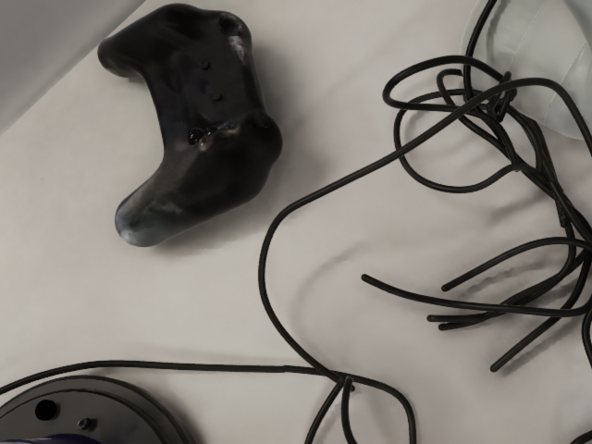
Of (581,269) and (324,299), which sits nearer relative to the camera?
(581,269)

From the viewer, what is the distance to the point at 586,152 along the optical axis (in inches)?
13.47

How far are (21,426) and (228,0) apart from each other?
303mm

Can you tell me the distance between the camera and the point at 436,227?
344 millimetres

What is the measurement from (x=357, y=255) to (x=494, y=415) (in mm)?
112

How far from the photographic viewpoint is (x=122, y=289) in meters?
0.368

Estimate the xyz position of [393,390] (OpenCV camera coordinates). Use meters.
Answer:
(0.052, 0.089, 0.316)

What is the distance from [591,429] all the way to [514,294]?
2.96 inches

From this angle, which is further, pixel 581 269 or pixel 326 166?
pixel 326 166

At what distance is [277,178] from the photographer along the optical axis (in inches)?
14.67

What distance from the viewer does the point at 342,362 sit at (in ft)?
1.083

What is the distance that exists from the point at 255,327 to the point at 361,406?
7.4cm

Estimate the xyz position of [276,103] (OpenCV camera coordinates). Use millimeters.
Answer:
(-13, -77, 390)

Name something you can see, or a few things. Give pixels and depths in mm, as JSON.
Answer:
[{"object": "black game controller", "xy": [195, 104], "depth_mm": 346}]

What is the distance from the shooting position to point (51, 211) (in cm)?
39.5

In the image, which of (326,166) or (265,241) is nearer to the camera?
(265,241)

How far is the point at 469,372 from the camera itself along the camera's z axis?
316 mm

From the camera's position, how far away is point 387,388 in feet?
1.039
